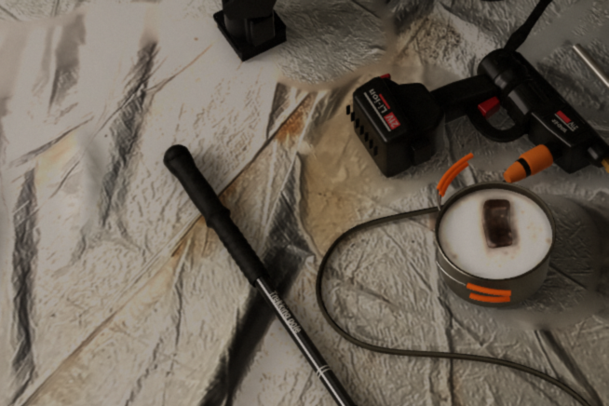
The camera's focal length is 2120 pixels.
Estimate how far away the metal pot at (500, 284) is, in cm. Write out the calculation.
True span ≈ 13.5 cm
Edge pixels: (453, 292), (520, 185)
Apparent span = sqrt((520 - 453)^2 + (292 - 185)^2) = 126 px
Distance from the camera = focal length * true span / apparent span = 2120 * 13.5 / 126 = 227.1 cm
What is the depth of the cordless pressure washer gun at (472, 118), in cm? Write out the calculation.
True span ≈ 24.1 cm
Edge pixels: (354, 131), (574, 108)
Apparent span = sqrt((574 - 354)^2 + (131 - 108)^2) = 221 px
Distance from the camera = focal length * true span / apparent span = 2120 * 24.1 / 221 = 231.2 cm
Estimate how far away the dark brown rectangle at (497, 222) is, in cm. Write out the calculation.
True span ≈ 2.9 cm
Edge pixels: (482, 224), (510, 222)
Apparent span = sqrt((510 - 482)^2 + (224 - 222)^2) = 28 px
Distance from the camera = focal length * true span / apparent span = 2120 * 2.9 / 28 = 219.6 cm
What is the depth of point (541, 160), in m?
2.312
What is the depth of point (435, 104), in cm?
233.5
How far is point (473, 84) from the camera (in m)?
2.365
